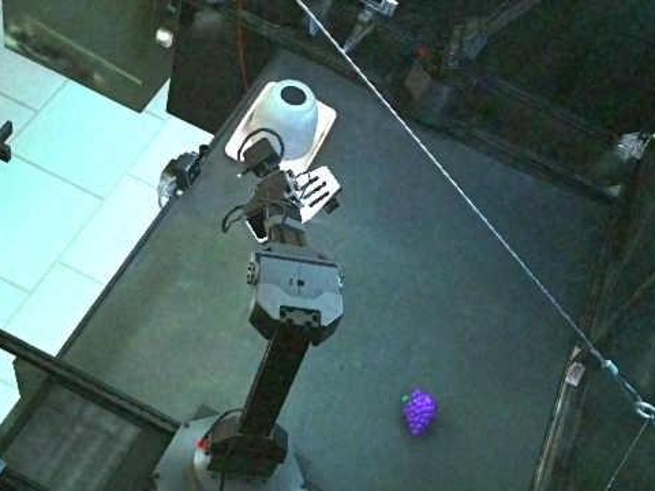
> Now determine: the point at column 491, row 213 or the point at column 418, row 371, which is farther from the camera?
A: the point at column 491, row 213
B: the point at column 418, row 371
A: the point at column 491, row 213
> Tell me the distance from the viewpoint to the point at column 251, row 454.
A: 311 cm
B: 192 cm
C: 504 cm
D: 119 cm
D: 119 cm
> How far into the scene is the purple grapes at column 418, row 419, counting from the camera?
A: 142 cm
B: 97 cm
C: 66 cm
A: 142 cm
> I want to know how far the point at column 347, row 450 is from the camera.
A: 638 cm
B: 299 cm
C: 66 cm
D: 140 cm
D: 140 cm
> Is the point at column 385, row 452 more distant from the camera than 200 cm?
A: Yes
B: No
B: No
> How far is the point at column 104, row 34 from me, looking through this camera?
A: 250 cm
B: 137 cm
A: 250 cm
